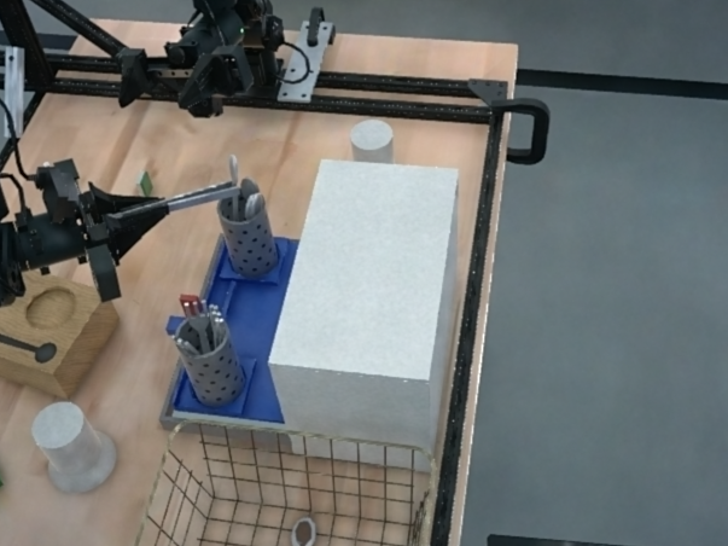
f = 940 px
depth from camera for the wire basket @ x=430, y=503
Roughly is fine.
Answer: ~91 centimeters
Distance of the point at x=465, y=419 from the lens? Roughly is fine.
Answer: ~110 centimeters
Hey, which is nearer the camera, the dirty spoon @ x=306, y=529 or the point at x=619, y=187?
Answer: The dirty spoon @ x=306, y=529
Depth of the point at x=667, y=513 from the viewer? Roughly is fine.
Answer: ~189 centimeters
